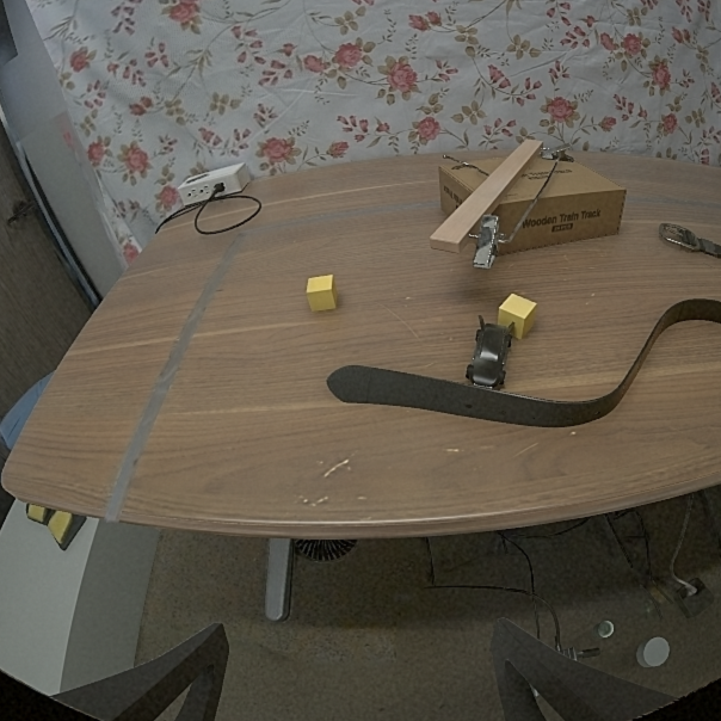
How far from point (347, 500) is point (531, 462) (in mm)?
129

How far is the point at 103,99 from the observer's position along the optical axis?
59.8cm

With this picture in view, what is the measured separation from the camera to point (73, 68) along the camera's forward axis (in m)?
0.524

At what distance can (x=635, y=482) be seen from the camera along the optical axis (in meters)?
0.221

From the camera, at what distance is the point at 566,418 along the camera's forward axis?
26.0 centimetres

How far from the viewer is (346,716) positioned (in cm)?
71.2

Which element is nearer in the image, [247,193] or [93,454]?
[93,454]

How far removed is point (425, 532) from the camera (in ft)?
0.824

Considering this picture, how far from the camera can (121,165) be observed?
708 millimetres

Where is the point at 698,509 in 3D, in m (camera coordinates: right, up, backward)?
(1.071, -0.470, -0.874)

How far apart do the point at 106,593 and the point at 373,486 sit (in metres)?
1.087

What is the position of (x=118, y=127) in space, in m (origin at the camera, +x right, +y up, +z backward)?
(-0.528, 0.509, -0.651)

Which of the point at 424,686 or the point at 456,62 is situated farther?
the point at 424,686

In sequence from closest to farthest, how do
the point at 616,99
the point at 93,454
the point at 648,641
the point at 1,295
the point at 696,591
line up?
the point at 93,454 < the point at 648,641 < the point at 616,99 < the point at 696,591 < the point at 1,295

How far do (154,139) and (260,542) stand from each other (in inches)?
44.24

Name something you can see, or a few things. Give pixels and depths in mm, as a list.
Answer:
- wooden hanger (470, 219): 337 mm
- white power box (202, 184): 714 mm
- yellow cube (320, 297): 392 mm
- belt (395, 382): 305 mm
- black toy car (486, 357): 306 mm

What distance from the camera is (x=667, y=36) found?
1.525ft

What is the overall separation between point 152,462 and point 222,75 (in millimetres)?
715
